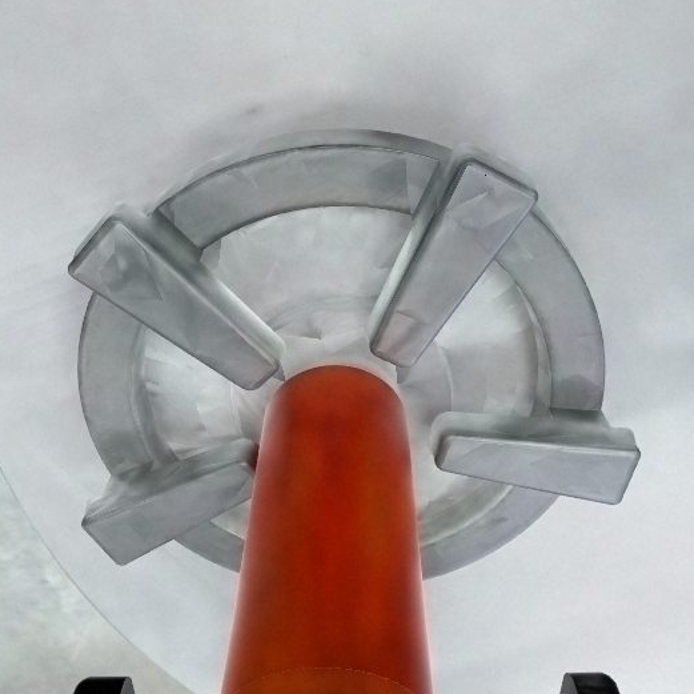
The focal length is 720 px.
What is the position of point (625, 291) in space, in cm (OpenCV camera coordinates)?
(6.9, -1.4, 17.7)

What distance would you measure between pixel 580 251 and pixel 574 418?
0.041m

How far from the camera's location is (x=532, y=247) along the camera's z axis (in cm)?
15.9

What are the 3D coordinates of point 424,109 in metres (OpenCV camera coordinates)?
(0.017, -0.051, 0.156)

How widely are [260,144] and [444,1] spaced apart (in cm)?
4.7

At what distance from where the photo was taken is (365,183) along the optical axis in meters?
0.152

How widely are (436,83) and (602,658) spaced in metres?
0.198

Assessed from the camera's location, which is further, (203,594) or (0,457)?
(203,594)

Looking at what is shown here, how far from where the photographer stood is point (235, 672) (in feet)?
0.353

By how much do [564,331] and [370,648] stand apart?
0.306ft

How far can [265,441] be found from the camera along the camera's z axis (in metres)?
0.158

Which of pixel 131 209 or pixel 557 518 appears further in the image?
pixel 557 518

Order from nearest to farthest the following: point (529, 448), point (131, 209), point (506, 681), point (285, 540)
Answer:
point (285, 540) < point (131, 209) < point (529, 448) < point (506, 681)

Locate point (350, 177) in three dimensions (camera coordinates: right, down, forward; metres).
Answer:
(0.001, -0.036, 0.152)

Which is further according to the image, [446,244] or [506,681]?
[506,681]

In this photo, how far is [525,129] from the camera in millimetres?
158

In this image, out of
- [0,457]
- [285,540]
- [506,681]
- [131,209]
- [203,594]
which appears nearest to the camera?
[285,540]

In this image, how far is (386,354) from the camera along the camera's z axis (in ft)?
0.515

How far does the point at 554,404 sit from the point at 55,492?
0.466 ft

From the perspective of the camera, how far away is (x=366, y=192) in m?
0.153

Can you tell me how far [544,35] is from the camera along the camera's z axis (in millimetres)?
149

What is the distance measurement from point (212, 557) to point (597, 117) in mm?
152

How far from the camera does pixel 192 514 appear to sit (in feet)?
0.584
